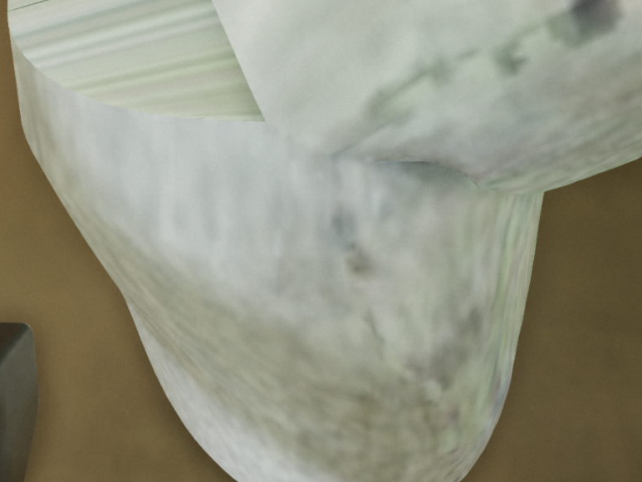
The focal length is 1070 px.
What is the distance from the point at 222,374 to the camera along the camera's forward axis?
0.08 meters

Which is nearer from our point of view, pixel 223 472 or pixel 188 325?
pixel 188 325

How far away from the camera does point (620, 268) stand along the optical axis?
0.464 ft

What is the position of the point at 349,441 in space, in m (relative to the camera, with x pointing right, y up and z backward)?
(0.002, -0.015, -0.081)

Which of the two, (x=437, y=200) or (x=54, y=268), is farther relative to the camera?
(x=54, y=268)

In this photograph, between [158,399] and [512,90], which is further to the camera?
[158,399]

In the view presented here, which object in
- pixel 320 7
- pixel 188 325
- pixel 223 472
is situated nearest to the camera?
pixel 320 7

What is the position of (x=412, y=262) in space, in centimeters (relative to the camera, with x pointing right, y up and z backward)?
(0.6, -0.1, -6.5)

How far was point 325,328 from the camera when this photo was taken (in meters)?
0.07

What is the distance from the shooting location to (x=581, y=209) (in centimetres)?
14.5

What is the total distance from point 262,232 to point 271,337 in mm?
11

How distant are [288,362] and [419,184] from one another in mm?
17

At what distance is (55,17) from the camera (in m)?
0.09

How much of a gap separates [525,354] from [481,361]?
6.5 centimetres

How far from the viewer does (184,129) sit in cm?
6.3

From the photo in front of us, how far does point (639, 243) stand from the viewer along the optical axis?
0.14m

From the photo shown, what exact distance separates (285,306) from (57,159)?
24 millimetres

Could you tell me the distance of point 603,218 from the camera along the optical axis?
144 mm

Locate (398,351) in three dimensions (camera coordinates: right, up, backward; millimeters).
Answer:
(5, -7, -68)

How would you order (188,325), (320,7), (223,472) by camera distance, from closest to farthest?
(320,7), (188,325), (223,472)

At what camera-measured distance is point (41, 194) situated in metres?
0.14
